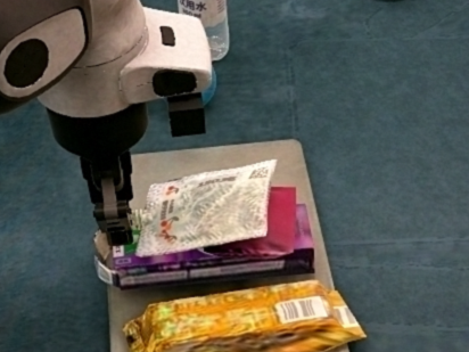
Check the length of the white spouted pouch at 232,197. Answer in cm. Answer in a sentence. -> My estimate is 14.4 cm.
